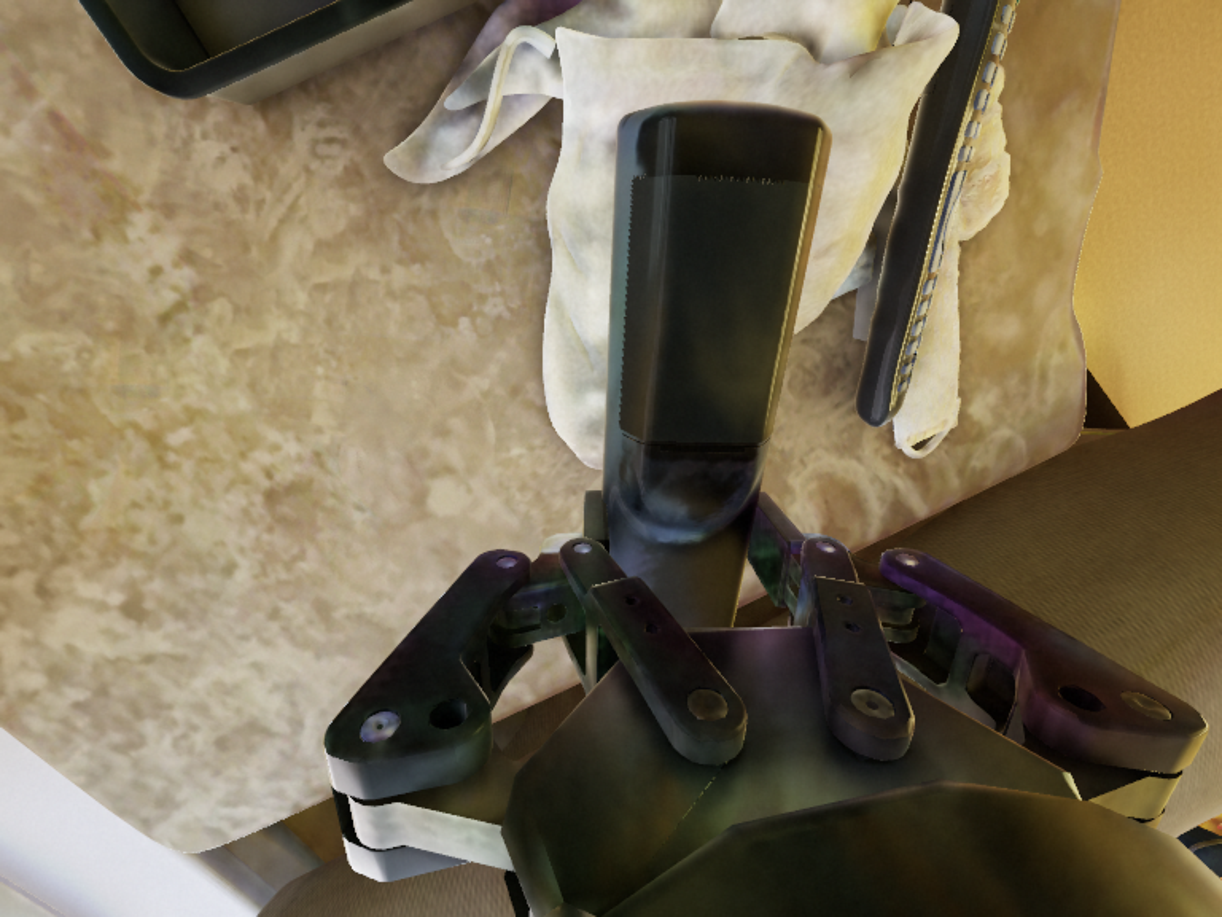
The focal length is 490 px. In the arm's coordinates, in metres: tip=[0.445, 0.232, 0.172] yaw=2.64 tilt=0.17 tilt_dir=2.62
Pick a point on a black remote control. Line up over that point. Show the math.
Black remote control: pixel (907, 285)
Where the gripper would land: (613, 438)
Error right in the picture ≈ 0.130 m
Error up in the picture ≈ 0.078 m
Picture right, in the arm's axes = (cos(yaw), sin(yaw)) = (cos(2.64), sin(2.64)) = (-0.877, 0.481)
Picture up, in the arm's axes = (-sin(yaw), cos(yaw)) = (-0.481, -0.877)
Move = error right * picture right + error up * picture up = 0.130 * (-0.877, 0.481) + 0.078 * (-0.481, -0.877) = (-0.152, -0.006) m
Target = tip + move = (0.445, 0.232) + (-0.152, -0.006) = (0.293, 0.226) m
Length of the move = sqrt((-0.152)^2 + (-0.006)^2) = 0.152 m
Lined up before the move (within 0.02 m)? 0.152 >= 0.02, so no
